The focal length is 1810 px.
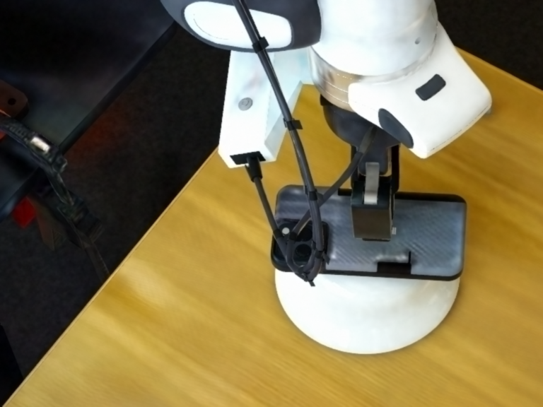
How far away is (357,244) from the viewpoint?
139.3cm

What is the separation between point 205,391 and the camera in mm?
1422

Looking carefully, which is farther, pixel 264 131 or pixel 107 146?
pixel 107 146

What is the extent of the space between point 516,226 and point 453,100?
0.318 metres

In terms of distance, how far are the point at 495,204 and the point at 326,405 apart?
22.8 cm

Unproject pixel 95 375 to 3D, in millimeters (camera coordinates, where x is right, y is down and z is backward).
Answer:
(-139, 136, -1435)

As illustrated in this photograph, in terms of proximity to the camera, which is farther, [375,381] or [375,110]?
[375,381]

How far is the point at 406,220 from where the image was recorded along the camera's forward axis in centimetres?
140.1

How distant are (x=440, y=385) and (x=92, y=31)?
0.464 m

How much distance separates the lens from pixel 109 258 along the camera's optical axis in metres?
2.340

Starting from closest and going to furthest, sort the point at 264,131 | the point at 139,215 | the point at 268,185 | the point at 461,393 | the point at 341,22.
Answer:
the point at 341,22
the point at 264,131
the point at 461,393
the point at 268,185
the point at 139,215

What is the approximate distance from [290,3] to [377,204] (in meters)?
0.209

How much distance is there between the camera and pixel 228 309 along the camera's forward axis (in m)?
1.459

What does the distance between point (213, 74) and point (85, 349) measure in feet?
3.532

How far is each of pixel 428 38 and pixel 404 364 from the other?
13.30 inches

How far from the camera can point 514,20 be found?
249.9 centimetres

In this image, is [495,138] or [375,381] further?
[495,138]

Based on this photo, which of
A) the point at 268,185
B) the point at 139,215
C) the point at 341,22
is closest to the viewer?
the point at 341,22

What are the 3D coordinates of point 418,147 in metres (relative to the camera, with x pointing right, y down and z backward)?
(0.096, -0.037, -1.182)

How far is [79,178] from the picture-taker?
2.407 m

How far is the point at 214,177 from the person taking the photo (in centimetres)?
152.5

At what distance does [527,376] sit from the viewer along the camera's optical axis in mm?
1413

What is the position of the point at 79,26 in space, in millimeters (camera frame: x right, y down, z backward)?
(-172, -159, -1624)
